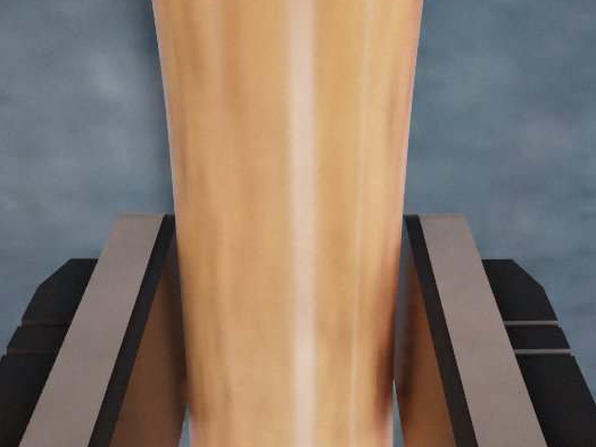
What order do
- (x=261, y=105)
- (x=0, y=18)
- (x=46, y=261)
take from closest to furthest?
(x=261, y=105) → (x=0, y=18) → (x=46, y=261)

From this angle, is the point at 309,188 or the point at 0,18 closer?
the point at 309,188

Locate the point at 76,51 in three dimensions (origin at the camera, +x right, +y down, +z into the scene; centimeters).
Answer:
(-3.9, -3.0, 13.6)

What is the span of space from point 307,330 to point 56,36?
8.5 centimetres

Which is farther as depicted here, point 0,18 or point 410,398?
point 0,18

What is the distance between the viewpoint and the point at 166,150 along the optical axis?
0.145 metres

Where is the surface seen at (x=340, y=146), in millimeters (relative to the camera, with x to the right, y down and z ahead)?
(4, -6, 65)

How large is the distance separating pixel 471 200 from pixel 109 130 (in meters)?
0.069

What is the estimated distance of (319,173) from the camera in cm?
6.6

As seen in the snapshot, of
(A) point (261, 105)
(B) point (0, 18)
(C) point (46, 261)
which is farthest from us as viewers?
(C) point (46, 261)

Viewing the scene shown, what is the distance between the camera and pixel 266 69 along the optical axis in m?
0.061

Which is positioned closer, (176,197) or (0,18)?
(176,197)

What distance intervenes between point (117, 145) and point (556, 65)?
0.081 metres

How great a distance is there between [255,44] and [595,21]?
0.306ft

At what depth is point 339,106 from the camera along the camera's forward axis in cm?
6.3

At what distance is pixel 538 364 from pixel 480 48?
79 mm

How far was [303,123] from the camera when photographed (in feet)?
0.207

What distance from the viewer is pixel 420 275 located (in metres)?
0.074

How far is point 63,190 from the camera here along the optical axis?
0.149 m

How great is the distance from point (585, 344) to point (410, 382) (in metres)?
0.099

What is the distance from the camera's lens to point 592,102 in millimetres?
139

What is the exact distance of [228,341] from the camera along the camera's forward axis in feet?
0.251

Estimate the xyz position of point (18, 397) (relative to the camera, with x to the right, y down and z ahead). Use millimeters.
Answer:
(-24, 15, 66)
